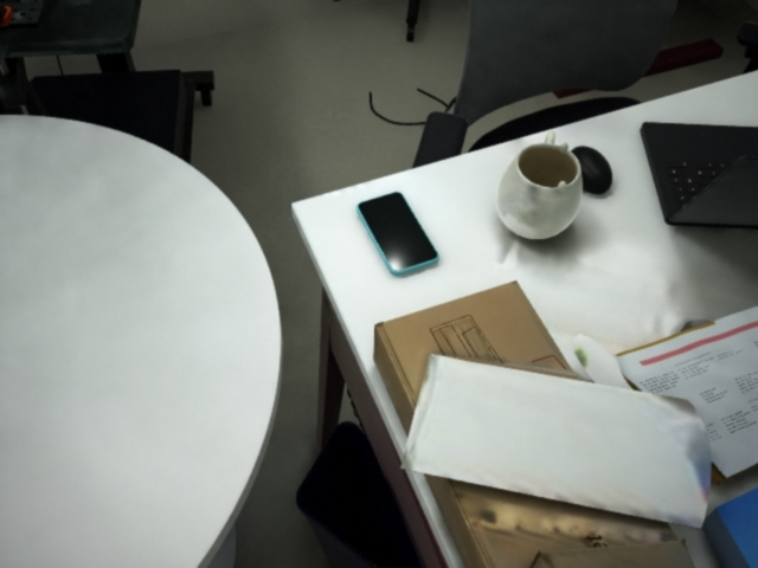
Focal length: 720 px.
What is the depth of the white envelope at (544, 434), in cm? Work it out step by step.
Actual span ≈ 29.3 cm
Edges: (415, 408), (711, 468)
Span in the image = √((711 - 415)² + (468 - 408)²) = 302 px
Depth = focal length × actual span / span in the image = 720 × 29.3 / 302 = 69.9 cm
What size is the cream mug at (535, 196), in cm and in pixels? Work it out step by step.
Actual span ≈ 12.7 cm
Edges: (506, 226), (575, 157)
Span in the image = √((575 - 506)² + (226 - 157)²) = 98 px
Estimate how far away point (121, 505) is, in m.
0.762
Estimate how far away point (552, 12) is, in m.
1.291
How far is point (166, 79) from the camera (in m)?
2.042
